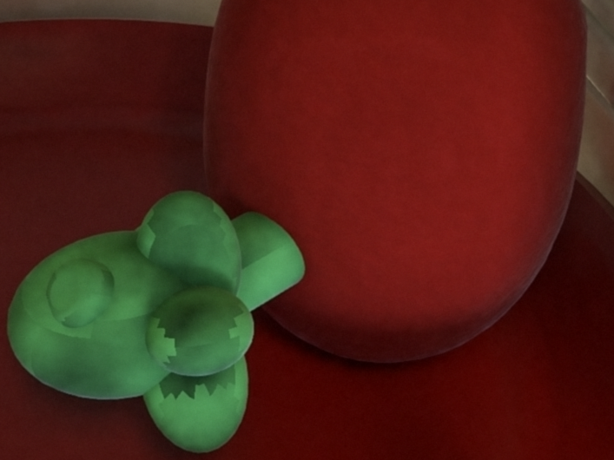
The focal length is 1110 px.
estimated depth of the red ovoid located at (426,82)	7.0 inches
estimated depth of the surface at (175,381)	7.1 inches
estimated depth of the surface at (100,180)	11.1 inches
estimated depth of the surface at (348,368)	9.3 inches
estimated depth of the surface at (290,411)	8.9 inches
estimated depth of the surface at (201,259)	7.1 inches
